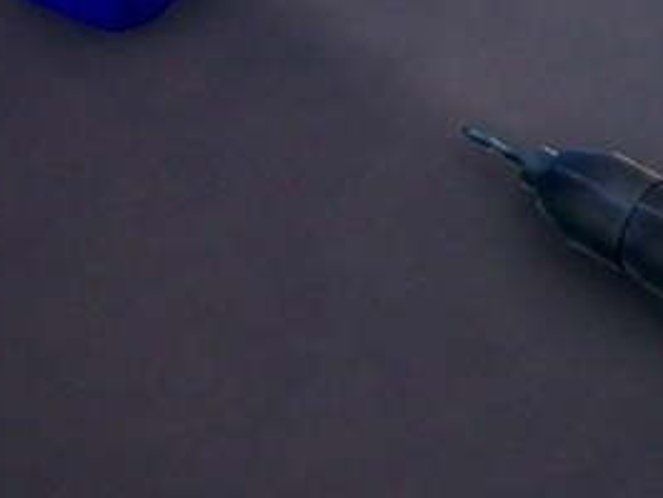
The depth of the point at (394, 304) is 500mm.
The depth of the point at (111, 163) is 540mm.
The depth of the point at (574, 51) is 551mm.
The depth of the point at (48, 183) is 537mm.
The depth of the point at (434, 243) is 511mm.
The depth of the point at (384, 103) is 545mm.
